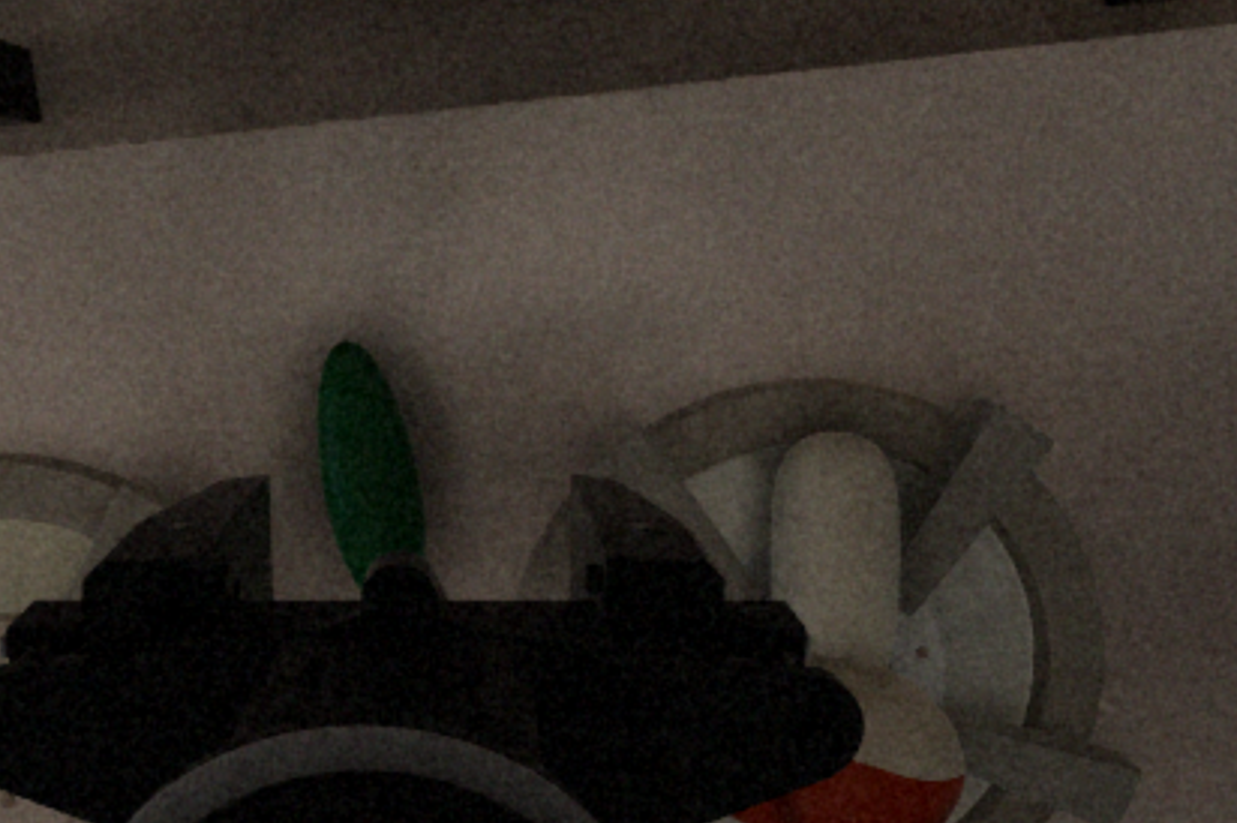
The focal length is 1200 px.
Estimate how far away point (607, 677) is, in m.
0.13
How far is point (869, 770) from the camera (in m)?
0.20
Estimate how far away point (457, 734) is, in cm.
8.7
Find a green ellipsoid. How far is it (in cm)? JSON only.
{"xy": [355, 388], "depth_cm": 23.6}
